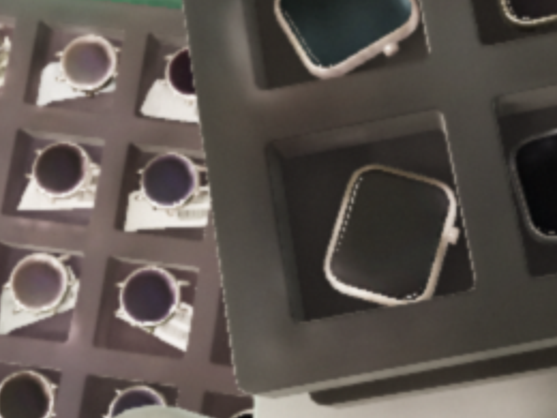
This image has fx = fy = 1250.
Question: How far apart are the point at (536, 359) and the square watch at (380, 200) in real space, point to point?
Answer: 2.9 in.

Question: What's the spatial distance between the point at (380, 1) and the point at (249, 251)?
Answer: 3.8 in.

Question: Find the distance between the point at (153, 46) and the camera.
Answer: 33.7 in.

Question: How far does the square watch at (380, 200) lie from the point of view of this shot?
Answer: 16.1 in.

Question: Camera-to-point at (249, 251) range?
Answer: 15.7 in.

